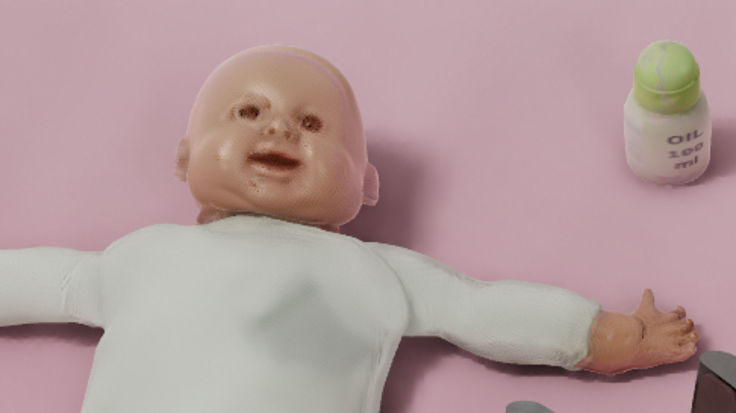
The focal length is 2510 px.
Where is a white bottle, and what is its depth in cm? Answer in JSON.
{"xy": [685, 156], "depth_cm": 159.6}
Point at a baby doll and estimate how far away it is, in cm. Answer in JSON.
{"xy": [271, 394], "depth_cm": 143.4}
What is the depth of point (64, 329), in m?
1.563
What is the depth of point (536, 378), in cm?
151.9
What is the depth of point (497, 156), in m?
1.644
